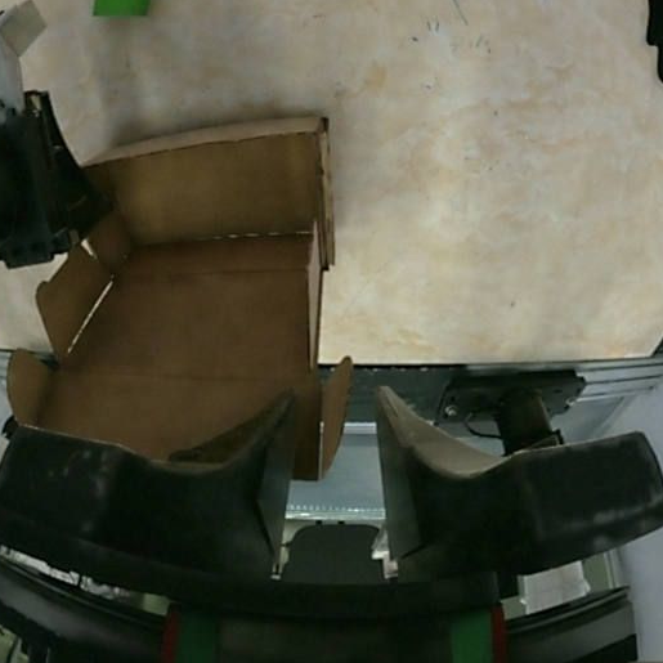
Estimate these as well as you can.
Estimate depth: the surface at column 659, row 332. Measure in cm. It's roughly 33.7 cm from the lens.
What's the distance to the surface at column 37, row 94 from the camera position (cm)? The camera is 11.2 cm from the surface at column 37, row 94.
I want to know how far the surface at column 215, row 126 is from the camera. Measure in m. Somewhere near 0.213 m.
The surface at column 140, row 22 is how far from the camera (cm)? It's about 15.2 cm away.
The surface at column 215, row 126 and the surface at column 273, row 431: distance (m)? My estimate is 0.215 m.
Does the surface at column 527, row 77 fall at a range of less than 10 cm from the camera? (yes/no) No
